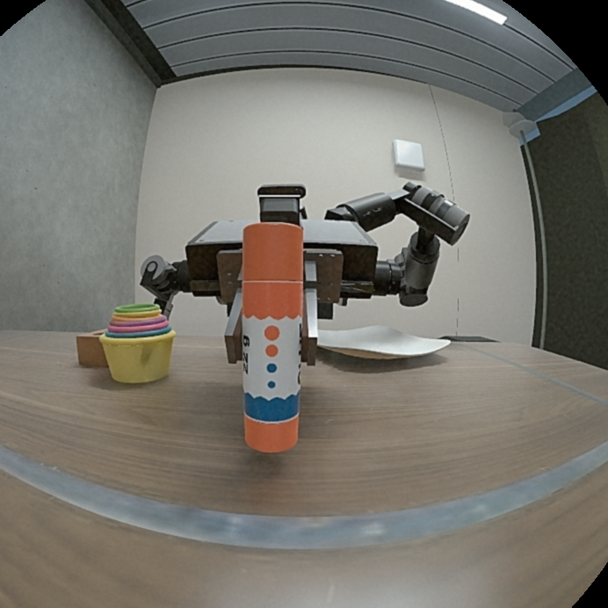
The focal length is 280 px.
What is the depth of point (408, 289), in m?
0.767
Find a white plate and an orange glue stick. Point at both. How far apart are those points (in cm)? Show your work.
White plate: pixel (364, 343), depth ~ 47.2 cm
Orange glue stick: pixel (280, 304), depth ~ 11.3 cm
Gap in the image plane ~ 15.8 cm
Depth gap = 47.2 - 11.3 = 35.9 cm
Distance = sqrt(gap in the image plane**2 + depth gap**2) = sqrt(15.8**2 + 35.9**2) = 39.2 cm
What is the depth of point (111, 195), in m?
1.124
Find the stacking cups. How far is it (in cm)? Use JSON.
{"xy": [136, 361], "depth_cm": 24.8}
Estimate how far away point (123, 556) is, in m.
0.067
